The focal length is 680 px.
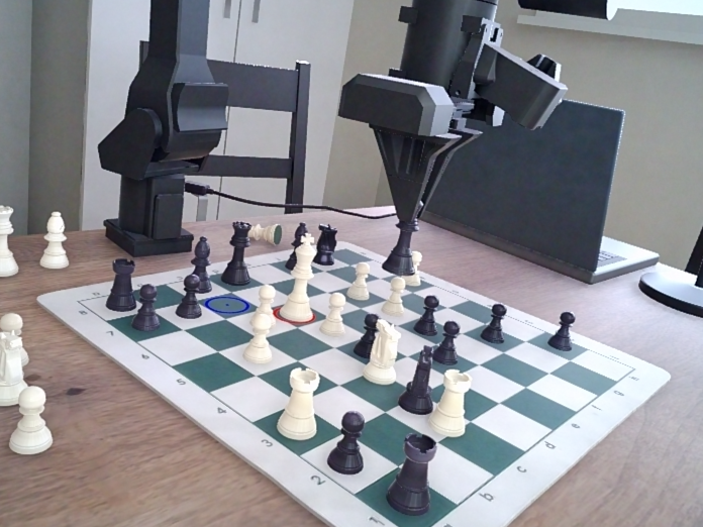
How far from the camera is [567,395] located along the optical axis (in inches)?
19.32

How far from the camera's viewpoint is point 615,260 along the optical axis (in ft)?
2.69

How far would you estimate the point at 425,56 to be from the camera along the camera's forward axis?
1.485 feet

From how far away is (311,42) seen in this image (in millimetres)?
2230

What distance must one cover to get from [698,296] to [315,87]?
5.768ft

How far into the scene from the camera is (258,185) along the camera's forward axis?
2283 millimetres

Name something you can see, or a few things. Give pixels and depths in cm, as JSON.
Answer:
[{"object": "white rook", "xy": [302, 412], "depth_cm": 38.0}]

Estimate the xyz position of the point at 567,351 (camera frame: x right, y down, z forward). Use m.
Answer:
(0.177, 0.072, 0.566)

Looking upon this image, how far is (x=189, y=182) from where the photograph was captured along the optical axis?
74.7 centimetres

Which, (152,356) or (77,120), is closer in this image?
(152,356)

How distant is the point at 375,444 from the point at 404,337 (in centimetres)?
15.7

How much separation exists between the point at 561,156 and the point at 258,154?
1.62 metres

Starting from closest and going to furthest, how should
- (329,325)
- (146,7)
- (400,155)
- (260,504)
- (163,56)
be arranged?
(260,504), (400,155), (329,325), (163,56), (146,7)

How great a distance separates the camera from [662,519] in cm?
37.5

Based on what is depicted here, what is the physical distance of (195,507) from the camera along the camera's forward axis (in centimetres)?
32.0

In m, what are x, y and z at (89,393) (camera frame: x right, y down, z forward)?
(-0.153, 0.075, 0.394)

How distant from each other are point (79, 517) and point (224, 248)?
1.302 feet

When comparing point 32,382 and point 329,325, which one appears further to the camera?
point 329,325
